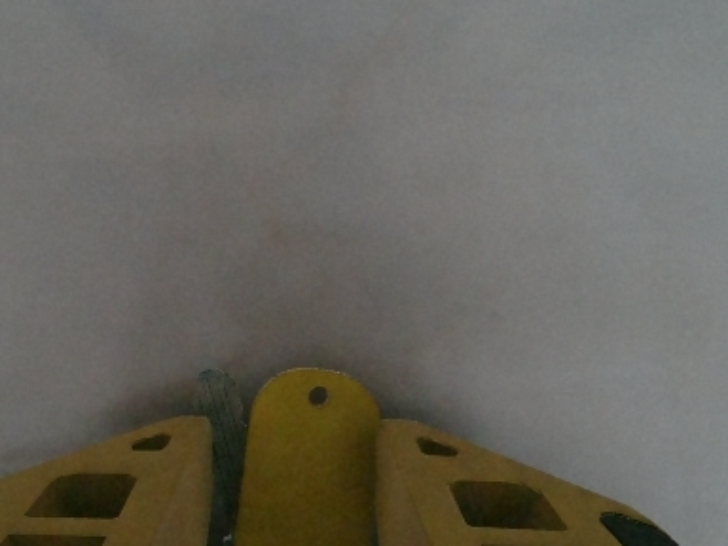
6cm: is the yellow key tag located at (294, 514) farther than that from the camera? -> Yep.
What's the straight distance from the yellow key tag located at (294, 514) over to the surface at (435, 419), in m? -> Approx. 0.028m.
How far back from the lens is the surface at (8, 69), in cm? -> Approx. 9.2cm.
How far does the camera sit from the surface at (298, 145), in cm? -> Approx. 9.9cm.
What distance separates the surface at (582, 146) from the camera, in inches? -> Approx. 4.1in.
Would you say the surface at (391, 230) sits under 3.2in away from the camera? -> Nope.
